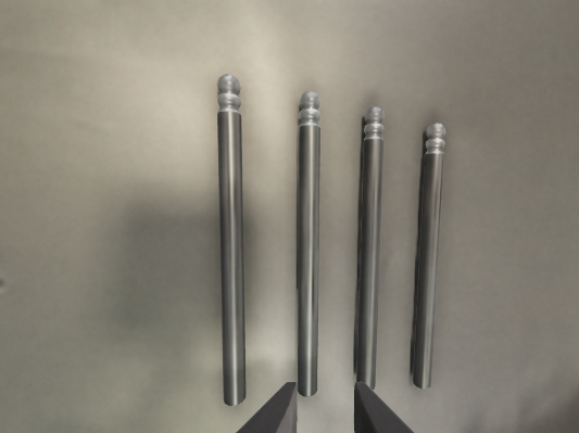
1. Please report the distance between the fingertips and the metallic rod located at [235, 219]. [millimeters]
My estimate: 74 millimetres.
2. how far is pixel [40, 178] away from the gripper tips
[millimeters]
It measures 127 millimetres.
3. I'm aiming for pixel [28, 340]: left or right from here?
Left, as far as I can tell.
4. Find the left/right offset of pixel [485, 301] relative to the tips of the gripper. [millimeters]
Just about 97 millimetres to the right.
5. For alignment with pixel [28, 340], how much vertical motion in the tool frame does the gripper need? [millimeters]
2 millimetres up in the wrist view.
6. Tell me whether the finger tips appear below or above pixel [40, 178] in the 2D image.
In the 2D image, the finger tips are below pixel [40, 178].
